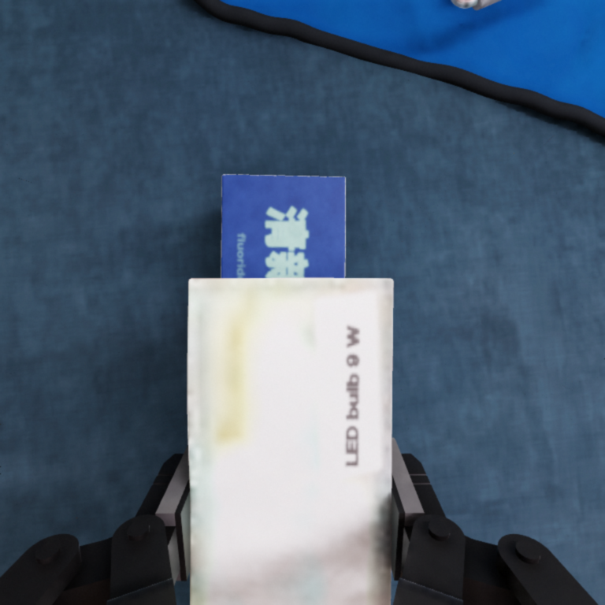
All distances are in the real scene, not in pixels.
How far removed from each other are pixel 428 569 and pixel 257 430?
2.05 inches

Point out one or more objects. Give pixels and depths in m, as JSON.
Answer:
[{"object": "white box", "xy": [306, 521], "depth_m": 0.113}]

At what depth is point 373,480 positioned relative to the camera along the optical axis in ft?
0.370

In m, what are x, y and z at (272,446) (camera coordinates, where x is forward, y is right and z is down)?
(0.112, -0.008, 0.040)

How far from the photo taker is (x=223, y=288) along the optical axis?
111 millimetres

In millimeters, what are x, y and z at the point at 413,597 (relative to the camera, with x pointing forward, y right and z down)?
(76, 21, 56)

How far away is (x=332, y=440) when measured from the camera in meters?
0.112

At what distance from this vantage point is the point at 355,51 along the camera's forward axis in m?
0.222

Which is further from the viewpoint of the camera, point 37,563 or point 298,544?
point 298,544

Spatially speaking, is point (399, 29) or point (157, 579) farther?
point (399, 29)

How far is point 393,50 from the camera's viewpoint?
0.223m

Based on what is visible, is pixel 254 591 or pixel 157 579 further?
pixel 254 591

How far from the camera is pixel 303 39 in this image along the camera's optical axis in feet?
0.727

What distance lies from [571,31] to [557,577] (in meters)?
0.271

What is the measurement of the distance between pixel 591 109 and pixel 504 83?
5.1cm

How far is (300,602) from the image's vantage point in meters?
0.113

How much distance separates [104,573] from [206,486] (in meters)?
0.030

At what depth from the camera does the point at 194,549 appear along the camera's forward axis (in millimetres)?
113
